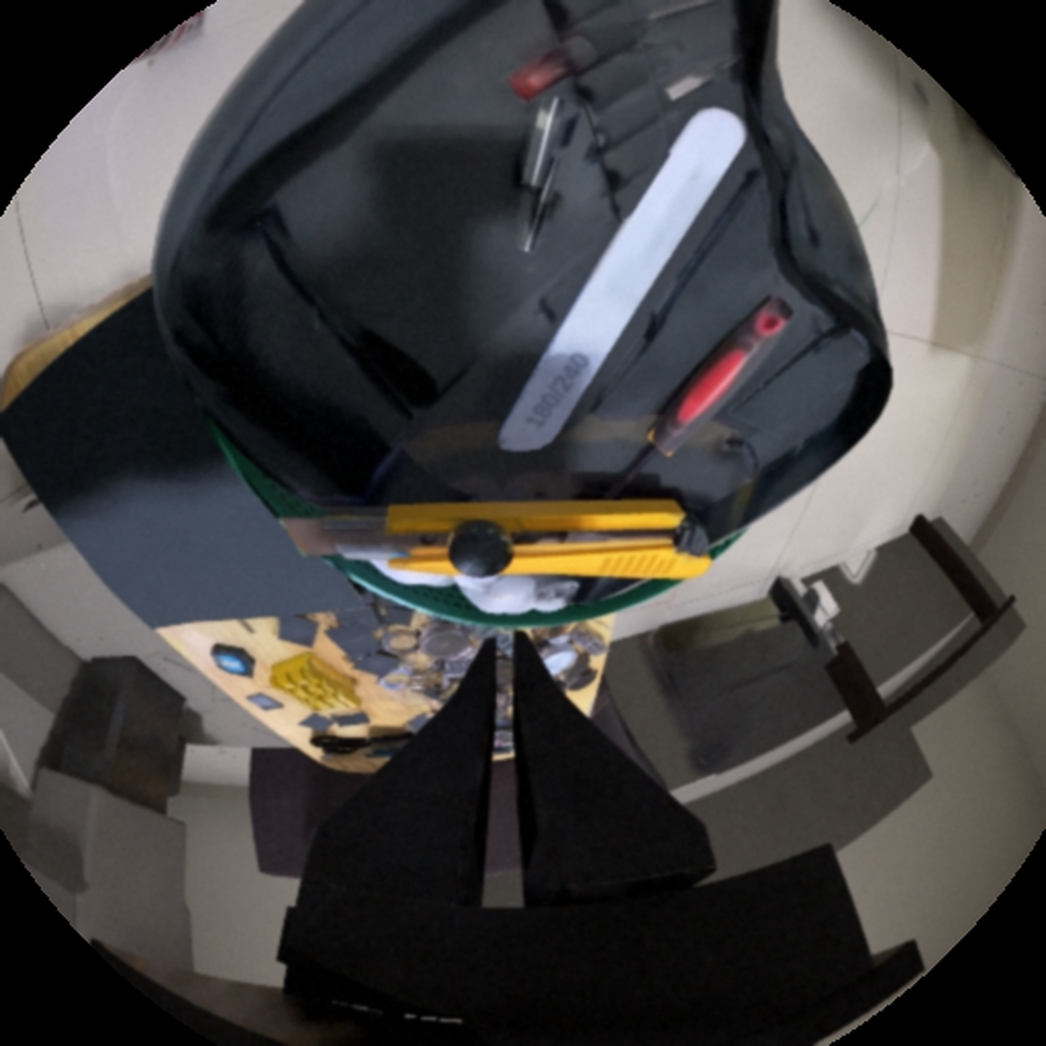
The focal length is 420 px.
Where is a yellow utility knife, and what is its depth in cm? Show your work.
Pixel: (609, 546)
Edges: (496, 502), (496, 575)
Apparent size = 575 - 502 = 73 px
Actual size ~ 2.9 cm
Distance = focal length * actual size / apparent size = 420 * 2.9 / 73 = 16.7 cm
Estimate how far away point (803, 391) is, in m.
0.156
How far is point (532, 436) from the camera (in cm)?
16.2
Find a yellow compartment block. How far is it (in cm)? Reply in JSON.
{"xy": [327, 685], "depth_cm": 31.5}
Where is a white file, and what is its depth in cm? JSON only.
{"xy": [677, 180], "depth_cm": 9.5}
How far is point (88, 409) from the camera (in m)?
0.139
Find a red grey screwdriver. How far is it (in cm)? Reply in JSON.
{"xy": [701, 407], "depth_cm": 15.1}
